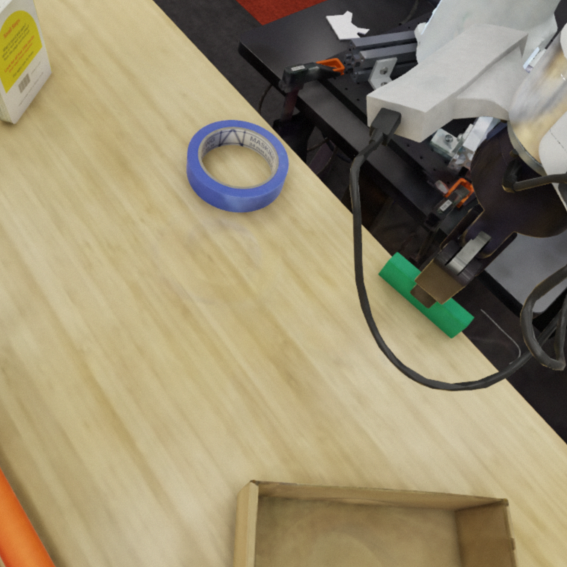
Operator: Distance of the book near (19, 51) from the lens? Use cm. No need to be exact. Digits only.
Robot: 46
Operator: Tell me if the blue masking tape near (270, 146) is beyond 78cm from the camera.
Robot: No
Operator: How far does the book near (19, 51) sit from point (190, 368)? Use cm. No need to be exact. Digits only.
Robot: 34
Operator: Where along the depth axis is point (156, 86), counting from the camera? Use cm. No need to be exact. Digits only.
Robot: 55
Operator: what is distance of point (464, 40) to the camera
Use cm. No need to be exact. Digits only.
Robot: 33
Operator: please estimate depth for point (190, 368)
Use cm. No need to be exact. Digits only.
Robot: 41
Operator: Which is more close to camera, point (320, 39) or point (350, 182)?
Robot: point (350, 182)
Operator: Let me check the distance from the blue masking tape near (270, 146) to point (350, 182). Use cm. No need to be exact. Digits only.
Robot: 28
